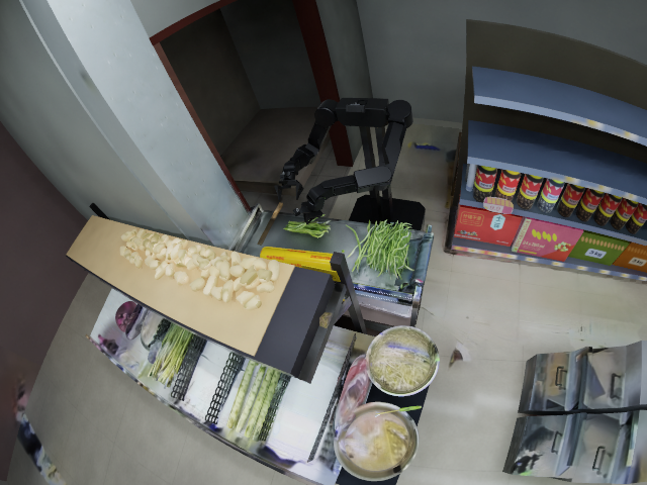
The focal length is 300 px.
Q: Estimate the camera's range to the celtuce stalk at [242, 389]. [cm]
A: 137
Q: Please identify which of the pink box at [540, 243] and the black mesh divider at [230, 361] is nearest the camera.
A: black mesh divider
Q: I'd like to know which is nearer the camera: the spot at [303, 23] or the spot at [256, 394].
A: spot at [256, 394]
